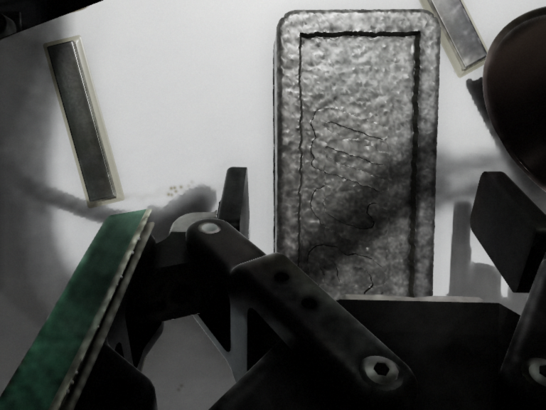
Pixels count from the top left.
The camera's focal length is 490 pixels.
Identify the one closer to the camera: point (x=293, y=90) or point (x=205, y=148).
point (x=293, y=90)
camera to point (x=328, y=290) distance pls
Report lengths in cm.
15.9
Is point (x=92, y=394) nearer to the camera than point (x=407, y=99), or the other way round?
point (x=92, y=394)
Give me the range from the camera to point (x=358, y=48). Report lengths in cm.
15.1
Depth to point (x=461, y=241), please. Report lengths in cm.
18.5
